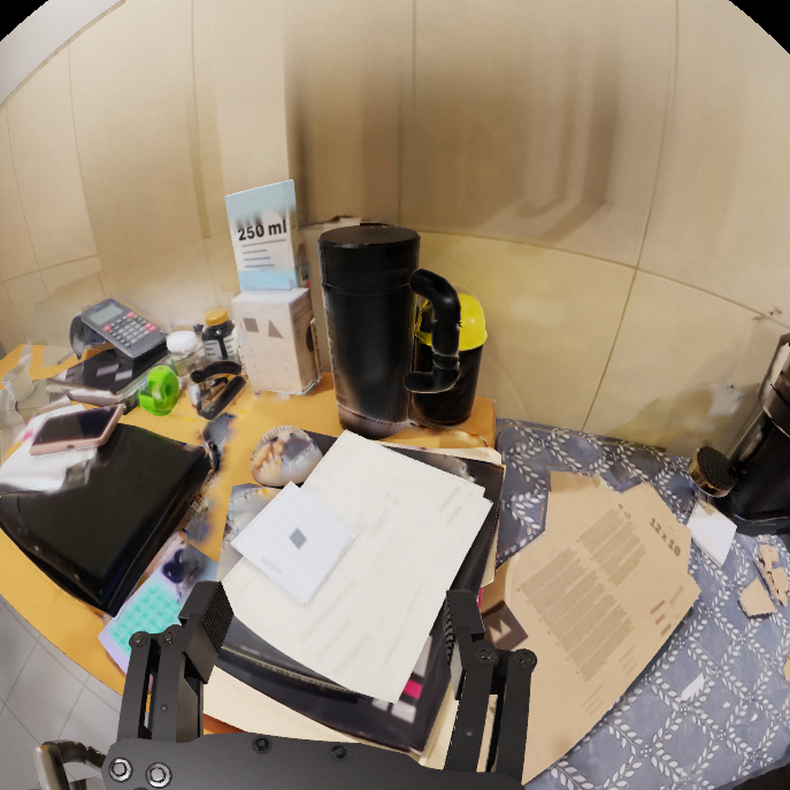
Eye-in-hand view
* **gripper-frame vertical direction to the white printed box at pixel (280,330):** up
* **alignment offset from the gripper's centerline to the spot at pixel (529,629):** right: 0.161 m, then down: 0.220 m
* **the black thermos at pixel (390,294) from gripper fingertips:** 0.291 m
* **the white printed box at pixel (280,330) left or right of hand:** left
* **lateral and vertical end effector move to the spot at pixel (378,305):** right: 0.009 m, then up: 0.067 m
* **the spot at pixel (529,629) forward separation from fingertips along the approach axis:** 0.145 m
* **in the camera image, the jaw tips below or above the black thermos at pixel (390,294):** below
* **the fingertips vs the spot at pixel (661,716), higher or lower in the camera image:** higher
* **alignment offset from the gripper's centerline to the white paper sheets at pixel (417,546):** right: 0.042 m, then down: 0.113 m
